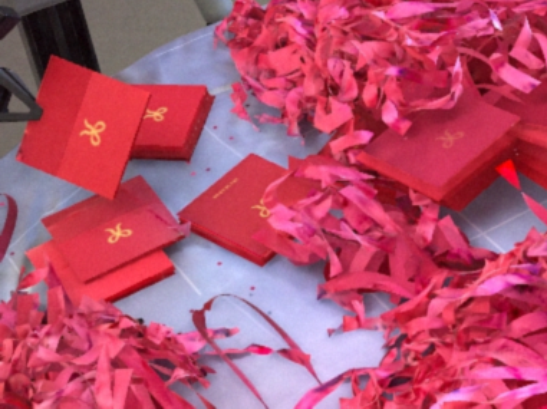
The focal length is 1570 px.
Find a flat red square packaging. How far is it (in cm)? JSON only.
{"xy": [79, 154], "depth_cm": 193.7}
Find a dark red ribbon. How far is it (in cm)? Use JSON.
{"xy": [200, 313], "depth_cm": 183.5}
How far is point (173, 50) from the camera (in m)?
2.27
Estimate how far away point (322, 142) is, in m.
2.06
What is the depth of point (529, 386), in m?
1.52
